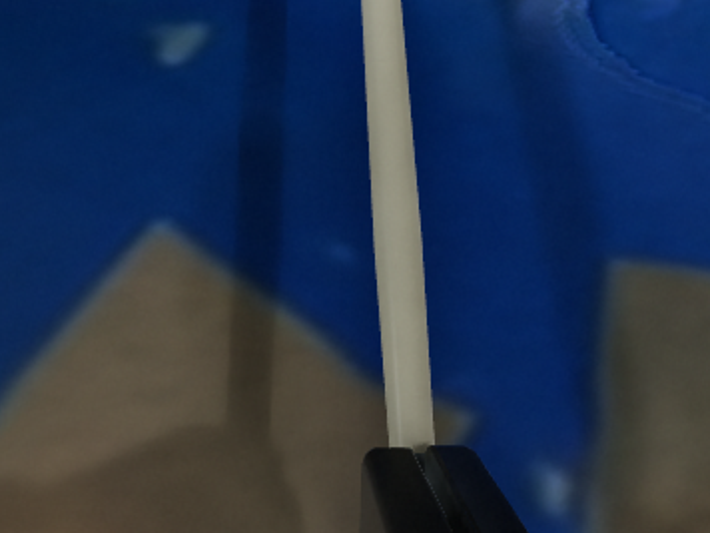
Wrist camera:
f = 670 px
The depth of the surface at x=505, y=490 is 4.8 inches.
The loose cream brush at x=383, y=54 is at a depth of 4.5 inches.
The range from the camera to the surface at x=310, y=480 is 4.7 inches.
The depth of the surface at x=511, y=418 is 5.0 inches.
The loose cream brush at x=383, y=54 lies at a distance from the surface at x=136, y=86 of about 2.3 inches.
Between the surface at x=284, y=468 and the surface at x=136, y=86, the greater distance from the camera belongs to the surface at x=136, y=86.
